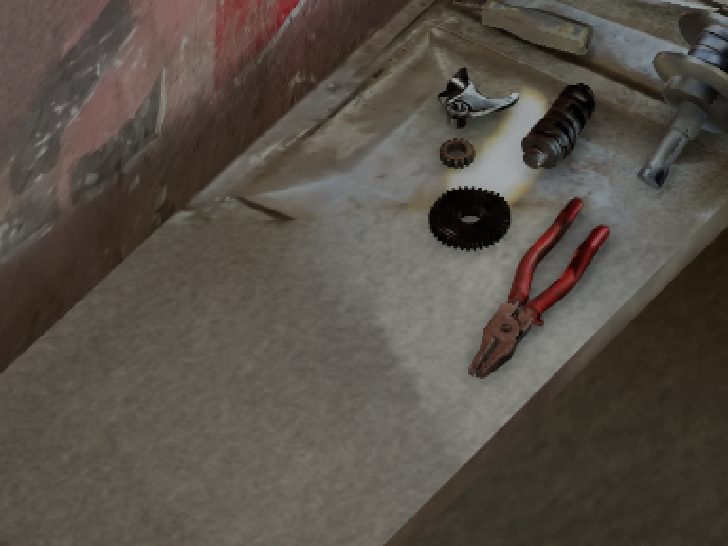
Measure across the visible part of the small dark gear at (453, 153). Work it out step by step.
Physical span ~ 3.4 cm
Endpoints: (439, 153), (475, 153)
Span in pixels = 475 - 439 = 36 px
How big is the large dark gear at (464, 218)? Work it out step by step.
Physical span ~ 7.5 cm
Endpoints: (428, 218), (509, 218)
Span in pixels = 509 - 428 = 81 px
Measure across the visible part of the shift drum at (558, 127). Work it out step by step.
Physical span ~ 3.9 cm
Endpoints: (544, 115), (575, 141)
Span in pixels = sqrt((575 - 544)**2 + (141 - 115)**2) = 40 px
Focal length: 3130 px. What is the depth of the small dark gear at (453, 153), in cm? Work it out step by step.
Depth = focal length * physical span / span in pixels = 3130 * 3.4 / 36 = 295.6 cm
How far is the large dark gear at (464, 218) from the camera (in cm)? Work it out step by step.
Depth = focal length * physical span / span in pixels = 3130 * 7.5 / 81 = 289.8 cm
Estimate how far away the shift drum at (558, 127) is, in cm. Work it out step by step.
Depth = focal length * physical span / span in pixels = 3130 * 3.9 / 40 = 305.2 cm
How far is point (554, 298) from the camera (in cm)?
282.1
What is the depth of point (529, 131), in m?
2.936
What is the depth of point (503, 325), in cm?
279.5
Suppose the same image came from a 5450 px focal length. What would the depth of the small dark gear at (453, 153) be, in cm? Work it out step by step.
Depth = focal length * physical span / span in pixels = 5450 * 3.4 / 36 = 514.7 cm
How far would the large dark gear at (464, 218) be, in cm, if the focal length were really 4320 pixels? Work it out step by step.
Depth = focal length * physical span / span in pixels = 4320 * 7.5 / 81 = 400.0 cm
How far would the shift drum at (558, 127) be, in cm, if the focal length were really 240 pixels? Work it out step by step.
Depth = focal length * physical span / span in pixels = 240 * 3.9 / 40 = 23.4 cm
